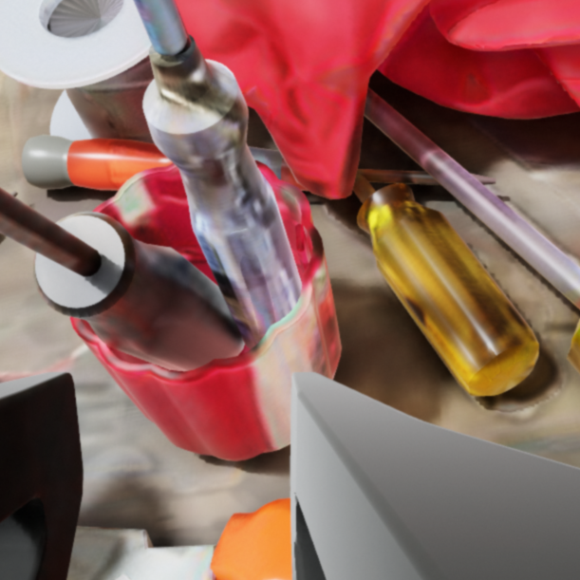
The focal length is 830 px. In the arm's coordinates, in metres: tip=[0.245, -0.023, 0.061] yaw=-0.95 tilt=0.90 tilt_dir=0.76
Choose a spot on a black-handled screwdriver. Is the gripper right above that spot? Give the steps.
Black-handled screwdriver: at (159, 308)
Going straight down, the gripper lands at: (294, 566)
Gap right in the picture: about -0.016 m
Gap up in the picture: about 0.035 m
Picture right, in the arm's axes = (cos(yaw), sin(yaw)) = (cos(-0.95), sin(-0.95)) = (0.582, -0.813)
Picture up, in the arm's axes = (-sin(yaw), cos(yaw)) = (0.813, 0.582)
Move = gap right * picture right + gap up * picture up = -0.016 * (0.582, -0.813) + 0.035 * (0.813, 0.582) = (0.019, 0.033) m
Goal = tip + move = (0.245, -0.023) + (0.019, 0.033) = (0.264, 0.010) m
Length of the move = sqrt(0.019^2 + 0.033^2) = 0.038 m
Lined up (within 0.02 m)? 0.038 >= 0.02, so no
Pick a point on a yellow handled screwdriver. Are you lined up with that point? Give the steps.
Yellow handled screwdriver: at (477, 308)
Going straight down, the gripper lands at: (294, 566)
Gap right in the picture: about 0.040 m
Gap up in the picture: about 0.053 m
Picture right, in the arm's axes = (cos(yaw), sin(yaw)) = (cos(-0.95), sin(-0.95)) = (0.582, -0.813)
Picture up, in the arm's axes = (-sin(yaw), cos(yaw)) = (0.813, 0.582)
Move = gap right * picture right + gap up * picture up = 0.040 * (0.582, -0.813) + 0.053 * (0.813, 0.582) = (0.066, -0.002) m
Goal = tip + move = (0.245, -0.023) + (0.066, -0.002) = (0.311, -0.025) m
Length of the move = sqrt(0.066^2 + (-0.002)^2) = 0.066 m
Lined up (within 0.02 m)? 0.066 >= 0.02, so no
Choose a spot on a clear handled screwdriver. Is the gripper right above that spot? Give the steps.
Clear handled screwdriver: at (229, 204)
Going straight down, the gripper lands at: (294, 566)
Gap right in the picture: about -0.003 m
Gap up in the picture: about 0.050 m
Picture right, in the arm's axes = (cos(yaw), sin(yaw)) = (cos(-0.95), sin(-0.95)) = (0.582, -0.813)
Picture up, in the arm's axes = (-sin(yaw), cos(yaw)) = (0.813, 0.582)
Move = gap right * picture right + gap up * picture up = -0.003 * (0.582, -0.813) + 0.050 * (0.813, 0.582) = (0.039, 0.032) m
Goal = tip + move = (0.245, -0.023) + (0.039, 0.032) = (0.284, 0.009) m
Length of the move = sqrt(0.039^2 + 0.032^2) = 0.050 m
Lined up (within 0.02 m)? 0.050 >= 0.02, so no
